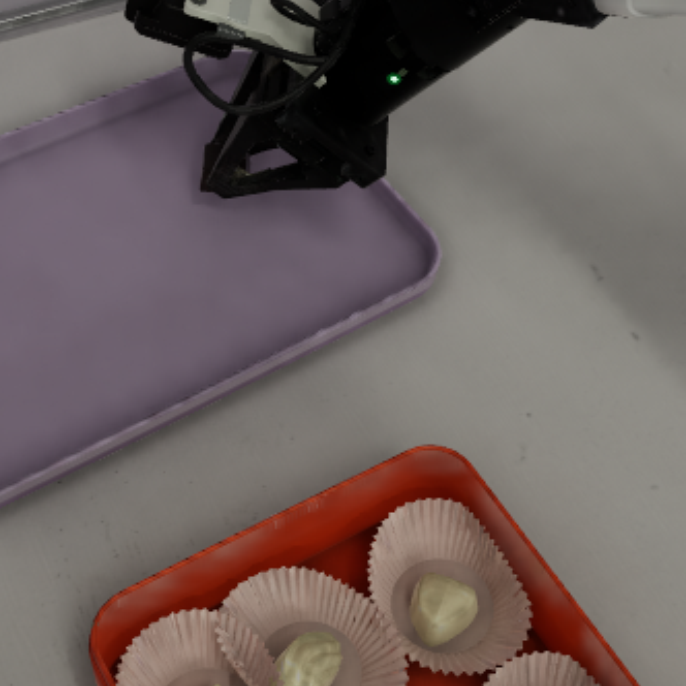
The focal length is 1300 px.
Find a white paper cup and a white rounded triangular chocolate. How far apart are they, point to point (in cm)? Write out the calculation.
White paper cup: pixel (418, 552), depth ≈ 61.1 cm
White rounded triangular chocolate: pixel (445, 618), depth ≈ 57.5 cm
Difference in the image plane ≈ 2.5 cm
Depth difference = 61.1 - 57.5 = 3.6 cm
Straight-line distance = √(difference in the image plane² + depth difference²) = √(2.5² + 3.6²) = 4.4 cm
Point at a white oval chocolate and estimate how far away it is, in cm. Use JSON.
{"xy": [323, 658], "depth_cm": 55.8}
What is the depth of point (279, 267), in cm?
72.2
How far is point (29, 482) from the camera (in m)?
0.617
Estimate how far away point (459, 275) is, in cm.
72.8
